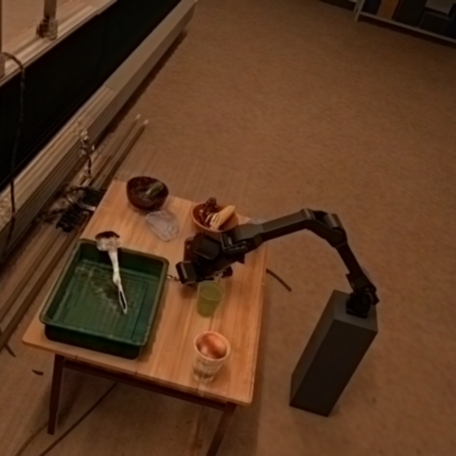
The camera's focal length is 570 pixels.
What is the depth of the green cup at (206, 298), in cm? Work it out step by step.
Real span ≈ 10.2 cm
Opposite edges: (199, 314), (215, 282)
Span in pixels = √((215 − 199)² + (314 − 282)²) = 36 px
Distance = focal length × real span / span in pixels = 570 × 10.2 / 36 = 161.5 cm
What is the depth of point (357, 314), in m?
1.767
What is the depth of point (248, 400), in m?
1.424
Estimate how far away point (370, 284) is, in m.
1.684
